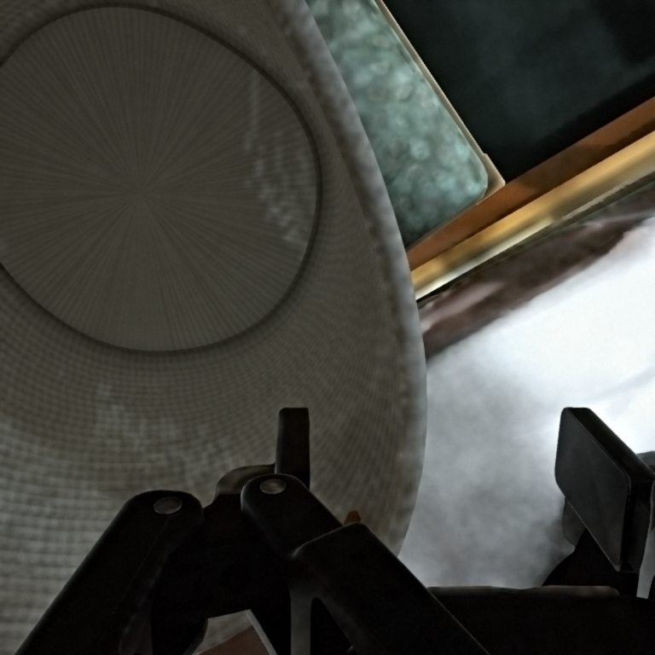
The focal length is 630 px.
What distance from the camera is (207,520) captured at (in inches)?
4.50

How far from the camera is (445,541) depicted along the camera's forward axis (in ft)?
1.945

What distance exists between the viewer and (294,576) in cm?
9.5

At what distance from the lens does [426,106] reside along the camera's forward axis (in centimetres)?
50.7

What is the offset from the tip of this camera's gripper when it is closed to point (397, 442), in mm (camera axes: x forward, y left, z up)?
(45, 4, -11)

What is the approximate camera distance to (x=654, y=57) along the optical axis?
41.25 inches

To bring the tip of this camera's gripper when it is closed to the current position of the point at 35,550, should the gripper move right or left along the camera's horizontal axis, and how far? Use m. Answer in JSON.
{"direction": "left", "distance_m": 0.207}

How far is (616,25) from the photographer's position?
1.039 m

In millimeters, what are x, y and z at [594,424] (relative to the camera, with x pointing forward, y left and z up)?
(149, -63, -23)

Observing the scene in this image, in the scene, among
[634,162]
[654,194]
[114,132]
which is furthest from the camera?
[634,162]

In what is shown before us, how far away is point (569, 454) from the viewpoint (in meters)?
0.156

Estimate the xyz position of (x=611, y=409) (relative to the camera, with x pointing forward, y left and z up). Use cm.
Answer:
(54.7, -24.5, -7.1)

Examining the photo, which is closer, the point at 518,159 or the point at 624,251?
the point at 624,251

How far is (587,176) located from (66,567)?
0.583 m

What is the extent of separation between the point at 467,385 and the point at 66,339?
36.3cm

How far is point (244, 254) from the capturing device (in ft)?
1.786

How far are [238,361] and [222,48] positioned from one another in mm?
255

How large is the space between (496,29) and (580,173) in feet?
1.754

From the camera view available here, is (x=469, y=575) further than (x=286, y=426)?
Yes

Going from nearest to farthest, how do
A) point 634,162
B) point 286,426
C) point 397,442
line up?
1. point 286,426
2. point 397,442
3. point 634,162

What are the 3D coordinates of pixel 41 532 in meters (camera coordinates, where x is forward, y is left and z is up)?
(0.399, 0.181, -0.129)

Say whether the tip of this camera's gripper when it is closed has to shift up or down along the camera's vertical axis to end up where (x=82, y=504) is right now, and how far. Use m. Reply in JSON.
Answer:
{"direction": "down", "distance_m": 0.091}

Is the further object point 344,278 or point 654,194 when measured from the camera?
point 654,194

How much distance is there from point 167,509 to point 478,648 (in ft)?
0.188

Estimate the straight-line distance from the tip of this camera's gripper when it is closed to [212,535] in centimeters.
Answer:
7.6

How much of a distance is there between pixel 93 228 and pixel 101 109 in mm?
99

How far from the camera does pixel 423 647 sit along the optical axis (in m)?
0.072
